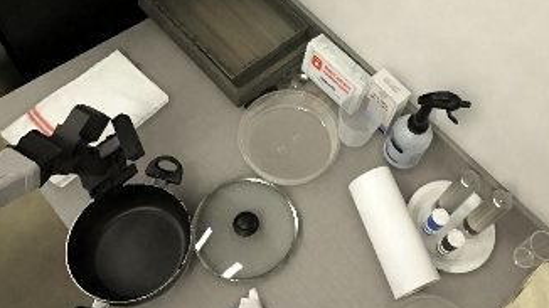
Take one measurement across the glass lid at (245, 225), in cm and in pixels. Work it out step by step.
Actual span ≈ 24.5 cm
Opposite edges: (245, 176), (245, 282)
Span in pixels = 282 − 176 = 106 px
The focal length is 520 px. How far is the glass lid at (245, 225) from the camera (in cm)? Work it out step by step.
Distance = focal length × actual span ÷ span in pixels = 520 × 24.5 ÷ 106 = 120.2 cm
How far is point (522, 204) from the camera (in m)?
1.259
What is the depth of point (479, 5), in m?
1.011
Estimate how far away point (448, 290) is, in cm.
121.9
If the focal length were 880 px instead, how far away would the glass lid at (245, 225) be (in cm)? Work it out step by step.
Distance = focal length × actual span ÷ span in pixels = 880 × 24.5 ÷ 106 = 203.4 cm
